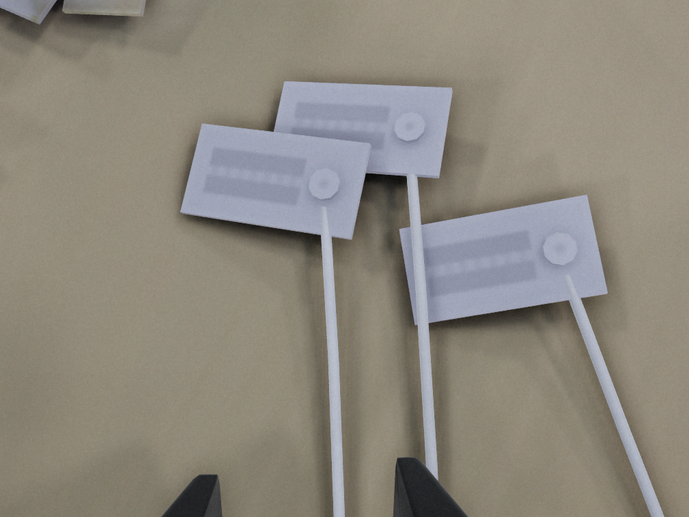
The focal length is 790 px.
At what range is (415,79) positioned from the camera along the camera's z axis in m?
0.187

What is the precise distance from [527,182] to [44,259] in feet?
0.349

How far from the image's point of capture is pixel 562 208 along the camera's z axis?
158 millimetres

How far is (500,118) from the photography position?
0.183 meters

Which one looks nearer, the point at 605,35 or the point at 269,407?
the point at 269,407

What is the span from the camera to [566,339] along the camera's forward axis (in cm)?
16.2

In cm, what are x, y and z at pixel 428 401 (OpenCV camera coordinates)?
(1.6, 2.7, 14.9)

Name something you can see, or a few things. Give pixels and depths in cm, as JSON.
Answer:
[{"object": "loose pale grey tag", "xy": [223, 184], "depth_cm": 16.7}]

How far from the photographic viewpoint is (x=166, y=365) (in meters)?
0.157

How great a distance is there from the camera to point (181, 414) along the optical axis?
0.153 m

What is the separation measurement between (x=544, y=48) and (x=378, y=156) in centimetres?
5.6

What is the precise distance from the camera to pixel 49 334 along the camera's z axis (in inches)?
6.26

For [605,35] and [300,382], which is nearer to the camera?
[300,382]

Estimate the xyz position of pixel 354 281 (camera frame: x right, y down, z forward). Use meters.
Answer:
(0.002, 0.005, 0.165)

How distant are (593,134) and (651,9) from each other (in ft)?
0.137

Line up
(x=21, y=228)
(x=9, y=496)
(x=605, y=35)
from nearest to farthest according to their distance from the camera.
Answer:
(x=9, y=496) < (x=21, y=228) < (x=605, y=35)

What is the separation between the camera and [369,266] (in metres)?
0.167
